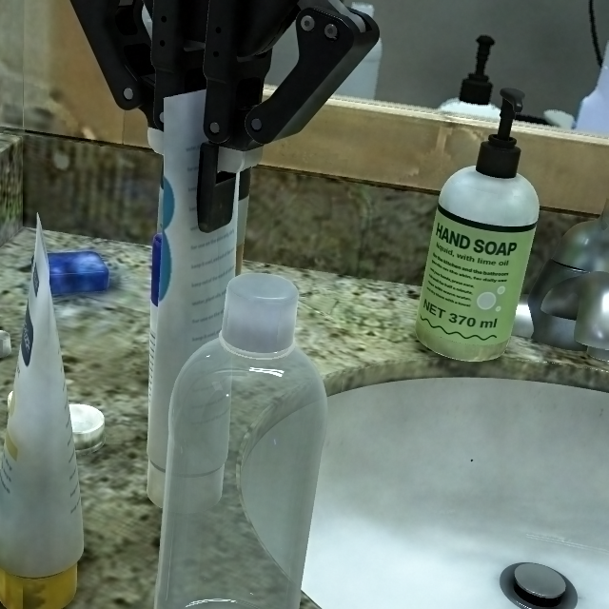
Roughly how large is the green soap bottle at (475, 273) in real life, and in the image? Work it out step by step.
Actual span ≈ 12.7 cm
Edge pixels: (459, 359), (494, 177)
Span in the image = sqrt((494 - 459)^2 + (359 - 177)^2) = 185 px
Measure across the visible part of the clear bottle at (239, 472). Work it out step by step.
Actual span ≈ 5.7 cm
Edge pixels: (165, 467), (317, 479)
Span in the image = sqrt((317 - 165)^2 + (479 - 467)^2) = 152 px
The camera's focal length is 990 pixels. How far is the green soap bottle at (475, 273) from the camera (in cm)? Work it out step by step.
Depth = focal length * actual span / span in the image = 990 * 12.7 / 185 = 68.0 cm
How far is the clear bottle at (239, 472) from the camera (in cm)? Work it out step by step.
Depth = focal length * actual span / span in the image = 990 * 5.7 / 152 = 37.1 cm
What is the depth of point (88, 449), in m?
0.524
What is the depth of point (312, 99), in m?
0.373
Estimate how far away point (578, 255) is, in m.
0.698
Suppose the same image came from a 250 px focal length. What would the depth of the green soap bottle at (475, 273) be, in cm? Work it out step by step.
Depth = focal length * actual span / span in the image = 250 * 12.7 / 185 = 17.2 cm
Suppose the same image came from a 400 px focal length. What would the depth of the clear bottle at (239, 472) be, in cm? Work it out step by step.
Depth = focal length * actual span / span in the image = 400 * 5.7 / 152 = 15.0 cm
